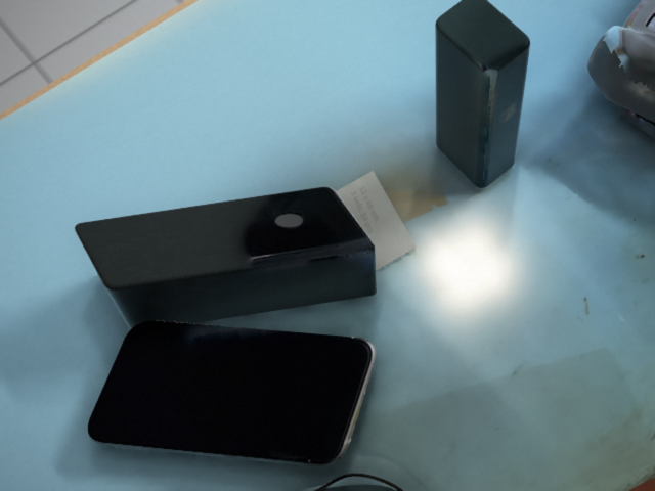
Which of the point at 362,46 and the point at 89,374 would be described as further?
the point at 362,46

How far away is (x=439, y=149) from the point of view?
0.627 meters

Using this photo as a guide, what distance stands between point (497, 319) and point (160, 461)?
0.710 feet

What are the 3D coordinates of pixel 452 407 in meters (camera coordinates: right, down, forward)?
(0.073, 0.094, 0.544)

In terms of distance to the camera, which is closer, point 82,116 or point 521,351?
point 521,351

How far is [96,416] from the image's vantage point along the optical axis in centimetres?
53.8

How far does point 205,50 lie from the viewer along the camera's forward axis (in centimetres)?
68.5

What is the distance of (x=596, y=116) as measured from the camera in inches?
24.77

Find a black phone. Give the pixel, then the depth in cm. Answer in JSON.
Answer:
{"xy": [296, 418], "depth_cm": 52.7}

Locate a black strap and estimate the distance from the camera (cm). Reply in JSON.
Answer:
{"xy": [352, 477], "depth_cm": 50.2}

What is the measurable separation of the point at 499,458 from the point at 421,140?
0.219 metres

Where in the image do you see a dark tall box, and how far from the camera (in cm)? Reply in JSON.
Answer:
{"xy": [489, 119], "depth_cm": 54.2}

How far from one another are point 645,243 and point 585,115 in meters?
0.102

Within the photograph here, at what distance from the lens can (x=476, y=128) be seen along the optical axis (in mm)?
556

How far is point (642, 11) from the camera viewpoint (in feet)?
2.025

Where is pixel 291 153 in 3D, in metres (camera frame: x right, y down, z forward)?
(-0.025, -0.062, 0.636)

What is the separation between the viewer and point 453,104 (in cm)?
56.3

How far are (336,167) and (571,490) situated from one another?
0.253m

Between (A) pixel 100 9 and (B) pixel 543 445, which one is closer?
(B) pixel 543 445

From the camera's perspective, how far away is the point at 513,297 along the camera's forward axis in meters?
0.573

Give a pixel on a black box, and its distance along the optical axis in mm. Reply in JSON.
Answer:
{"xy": [213, 300], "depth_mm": 558}
